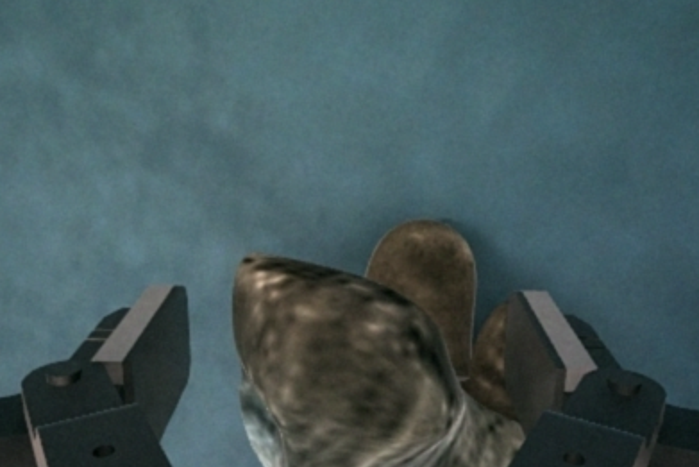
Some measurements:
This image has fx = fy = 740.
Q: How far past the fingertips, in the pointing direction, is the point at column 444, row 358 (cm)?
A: 0.6 centimeters
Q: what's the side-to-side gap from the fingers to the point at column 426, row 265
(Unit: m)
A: Right: 0.020 meters
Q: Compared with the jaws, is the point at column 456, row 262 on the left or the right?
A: Right
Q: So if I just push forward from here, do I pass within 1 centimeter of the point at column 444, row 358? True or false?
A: False
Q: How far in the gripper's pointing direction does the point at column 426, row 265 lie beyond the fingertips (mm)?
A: 39 millimeters
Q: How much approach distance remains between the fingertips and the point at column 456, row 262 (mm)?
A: 42 millimeters
